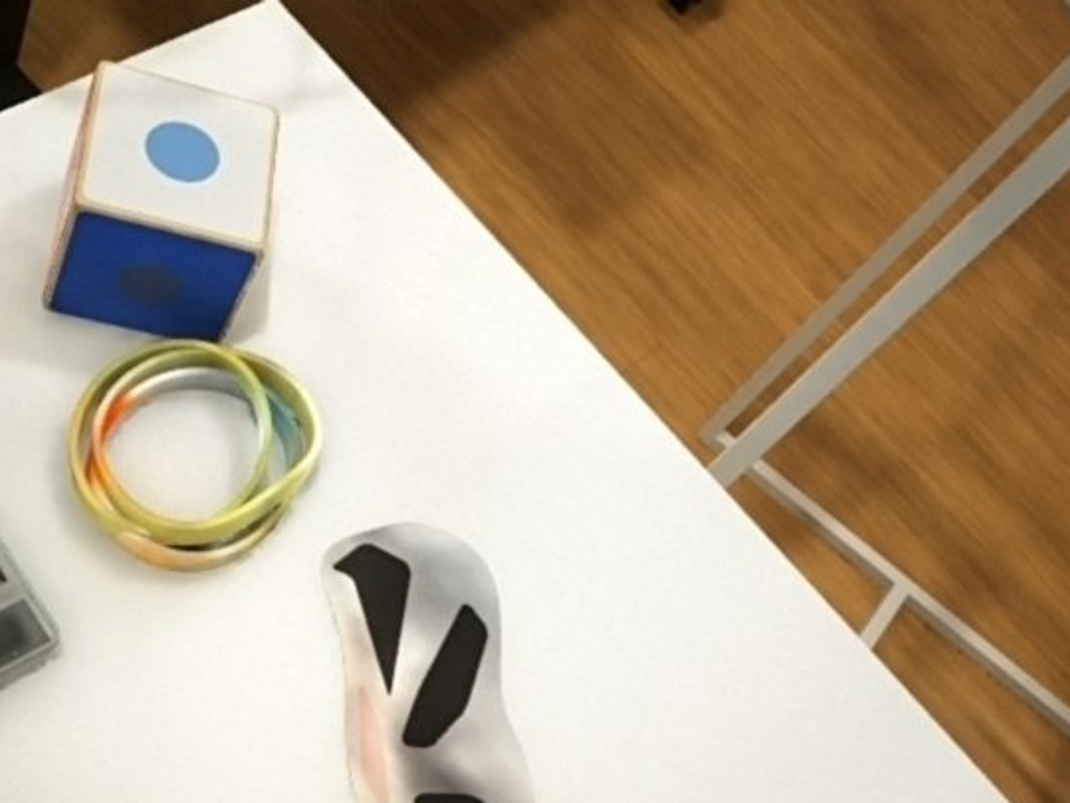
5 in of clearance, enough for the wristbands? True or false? true
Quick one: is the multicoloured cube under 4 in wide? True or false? true
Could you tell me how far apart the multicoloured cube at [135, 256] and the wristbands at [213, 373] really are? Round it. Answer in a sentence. The direct distance between the multicoloured cube at [135, 256] and the wristbands at [213, 373] works out to 2 in.
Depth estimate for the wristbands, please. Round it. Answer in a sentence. Relative to the camera, the wristbands sits at a depth of 19 in.
